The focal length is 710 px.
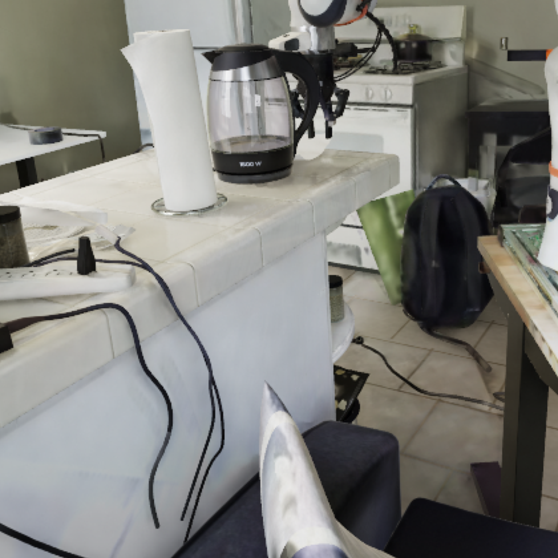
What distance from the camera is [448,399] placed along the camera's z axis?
7.508 ft

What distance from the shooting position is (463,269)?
260.7 cm

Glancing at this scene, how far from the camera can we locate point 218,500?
3.673 feet

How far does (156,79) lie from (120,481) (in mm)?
585

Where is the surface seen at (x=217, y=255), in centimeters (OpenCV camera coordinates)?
(-8.4, -3.3, 99.4)

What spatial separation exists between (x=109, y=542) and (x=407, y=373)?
1651 mm

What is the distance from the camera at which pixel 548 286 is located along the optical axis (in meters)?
1.194

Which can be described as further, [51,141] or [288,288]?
[51,141]

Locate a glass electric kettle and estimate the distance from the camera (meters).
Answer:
(249, 87), 1.252 meters

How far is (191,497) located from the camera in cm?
106.3

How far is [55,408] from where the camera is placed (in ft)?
2.712

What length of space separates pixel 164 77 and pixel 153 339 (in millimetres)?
420

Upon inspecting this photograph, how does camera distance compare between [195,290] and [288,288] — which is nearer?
[195,290]

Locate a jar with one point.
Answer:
[0,242]

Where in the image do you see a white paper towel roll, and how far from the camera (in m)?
(181, 116), 1.128 m

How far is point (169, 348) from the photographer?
0.967m

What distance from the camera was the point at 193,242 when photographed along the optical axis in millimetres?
1047

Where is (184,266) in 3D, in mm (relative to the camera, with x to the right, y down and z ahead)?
(-122, -17, 949)

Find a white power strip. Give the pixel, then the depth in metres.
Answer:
[3, 279], 0.892 metres

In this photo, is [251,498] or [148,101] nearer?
[251,498]

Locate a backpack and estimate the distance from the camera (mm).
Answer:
[429,245], 2540 mm

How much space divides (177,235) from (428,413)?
1.388 metres
